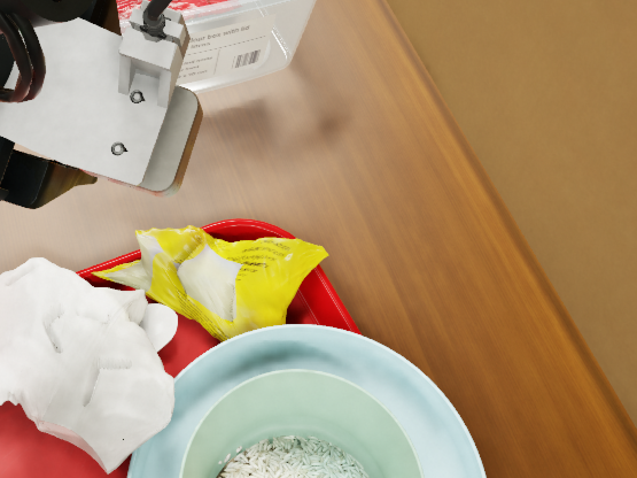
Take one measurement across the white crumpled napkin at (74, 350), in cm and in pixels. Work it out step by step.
Actual span ≈ 8.7 cm
Opposite edges: (41, 430), (101, 287)
Span in the image = √((101 - 41)² + (430 - 287)²) = 155 px
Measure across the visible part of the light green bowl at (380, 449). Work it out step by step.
Actual span ≈ 10.4 cm
Opposite edges: (195, 428), (403, 428)
Span in the image = 403 - 195 = 208 px
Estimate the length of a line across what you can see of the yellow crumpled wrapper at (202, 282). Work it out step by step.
Actual span ≈ 11.4 cm
Opposite edges: (104, 270), (294, 295)
Span in the image = √((294 - 104)² + (295 - 270)²) = 192 px
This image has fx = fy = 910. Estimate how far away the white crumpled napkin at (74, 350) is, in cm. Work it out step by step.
Depth = focal length · actual span / span in the image = 910 · 8.7 / 155 = 51.1 cm
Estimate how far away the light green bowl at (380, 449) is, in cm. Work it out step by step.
Depth = focal length · actual span / span in the image = 910 · 10.4 / 208 = 45.5 cm
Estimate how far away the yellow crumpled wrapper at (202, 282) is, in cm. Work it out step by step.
Depth = focal length · actual span / span in the image = 910 · 11.4 / 192 = 54.0 cm
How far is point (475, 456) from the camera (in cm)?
47.3
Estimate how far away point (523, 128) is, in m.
0.594
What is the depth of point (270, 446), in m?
0.488
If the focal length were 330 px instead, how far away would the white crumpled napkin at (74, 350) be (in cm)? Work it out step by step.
Depth = focal length · actual span / span in the image = 330 · 8.7 / 155 = 18.5 cm
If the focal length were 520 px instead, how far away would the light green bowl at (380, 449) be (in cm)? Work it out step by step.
Depth = focal length · actual span / span in the image = 520 · 10.4 / 208 = 26.0 cm
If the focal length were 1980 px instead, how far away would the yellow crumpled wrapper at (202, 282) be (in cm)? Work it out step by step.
Depth = focal length · actual span / span in the image = 1980 · 11.4 / 192 = 117.6 cm
